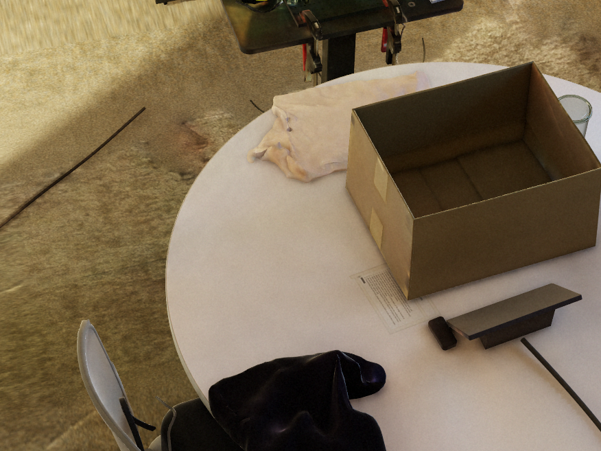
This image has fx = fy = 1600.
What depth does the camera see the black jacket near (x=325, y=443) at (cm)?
Around 319 centimeters

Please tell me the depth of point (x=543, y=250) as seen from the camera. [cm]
Around 364 centimeters

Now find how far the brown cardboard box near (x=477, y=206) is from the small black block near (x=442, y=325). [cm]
Around 29 centimeters

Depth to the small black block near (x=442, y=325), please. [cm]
Around 353 centimeters

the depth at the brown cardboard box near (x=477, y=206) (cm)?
Around 344 centimeters

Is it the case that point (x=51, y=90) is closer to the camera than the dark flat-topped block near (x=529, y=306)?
Nope

